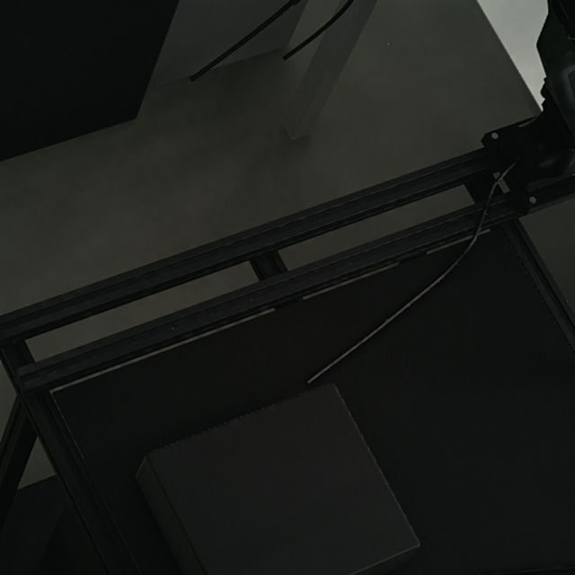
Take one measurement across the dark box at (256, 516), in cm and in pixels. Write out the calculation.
True size ≈ 27.0 cm
Endpoints: (170, 550), (380, 469)
Size in the image = √((380 − 170)² + (550 − 469)²) = 225 px
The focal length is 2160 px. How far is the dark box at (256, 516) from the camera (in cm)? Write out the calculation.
Distance = focal length × true size / size in the image = 2160 × 27.0 / 225 = 259.2 cm
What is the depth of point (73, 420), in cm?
260.8
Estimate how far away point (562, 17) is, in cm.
255.3
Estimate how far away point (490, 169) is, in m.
2.924
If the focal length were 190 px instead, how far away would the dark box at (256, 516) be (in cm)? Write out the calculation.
Distance = focal length × true size / size in the image = 190 × 27.0 / 225 = 22.8 cm
